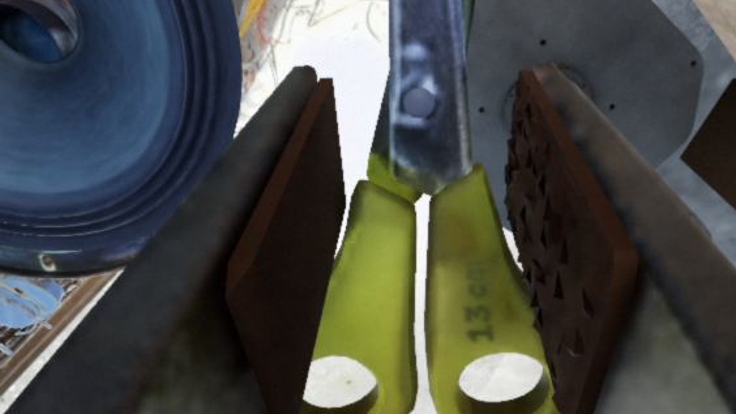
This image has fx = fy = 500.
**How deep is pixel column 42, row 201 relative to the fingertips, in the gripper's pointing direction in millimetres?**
Approx. 112 millimetres.

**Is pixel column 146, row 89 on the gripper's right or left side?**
The answer is left.

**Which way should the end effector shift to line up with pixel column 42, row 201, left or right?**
Going by the photo, left.

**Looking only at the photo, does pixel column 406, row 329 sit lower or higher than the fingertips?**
Pixel column 406, row 329 is lower in the photo.

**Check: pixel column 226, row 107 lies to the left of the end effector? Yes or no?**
yes

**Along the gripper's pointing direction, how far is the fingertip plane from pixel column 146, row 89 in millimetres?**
Still 123 millimetres.

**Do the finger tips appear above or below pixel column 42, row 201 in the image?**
In the image, the finger tips are above pixel column 42, row 201.

